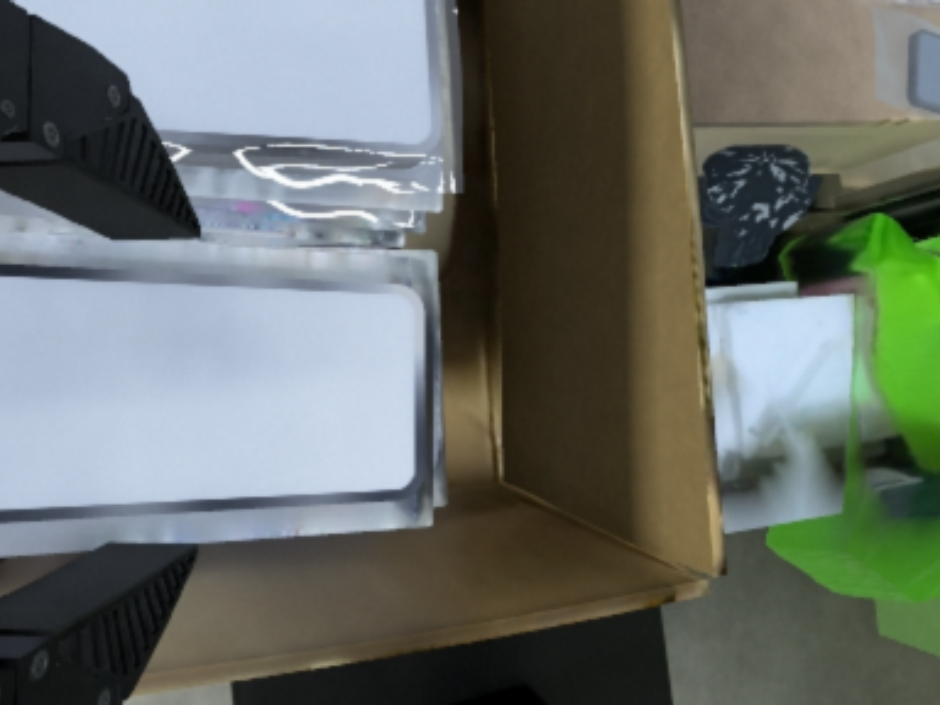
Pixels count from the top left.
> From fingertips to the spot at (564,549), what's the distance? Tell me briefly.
About 0.188 m.
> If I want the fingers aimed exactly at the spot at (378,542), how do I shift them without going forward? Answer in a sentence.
You'd go 0.050 m to the right and 0.079 m down.
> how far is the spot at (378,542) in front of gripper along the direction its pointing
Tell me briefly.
Around 0.124 m to go.
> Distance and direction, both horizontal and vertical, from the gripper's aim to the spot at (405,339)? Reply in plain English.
0.071 m to the right and 0.018 m up in the gripper frame.
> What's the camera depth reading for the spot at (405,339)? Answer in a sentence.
That's 0.230 m.
